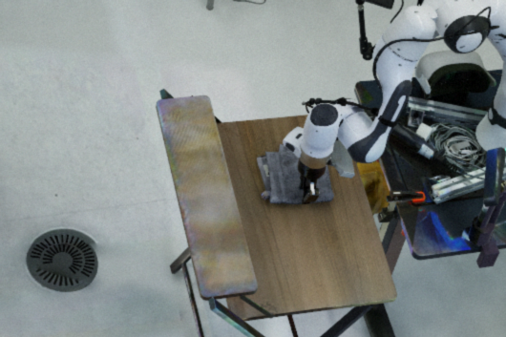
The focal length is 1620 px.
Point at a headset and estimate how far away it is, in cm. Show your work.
Location: (453, 76)
Opposite edges: (415, 77), (485, 68)
Size in pixels = sqrt((485 - 415)^2 + (77 - 68)^2) = 71 px
True size ≈ 19.7 cm
Distance from the camera = focal length * true size / size in pixels = 1620 * 19.7 / 71 = 449.5 cm
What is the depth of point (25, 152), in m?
5.162
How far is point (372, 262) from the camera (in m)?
4.319
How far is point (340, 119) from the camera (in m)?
4.097
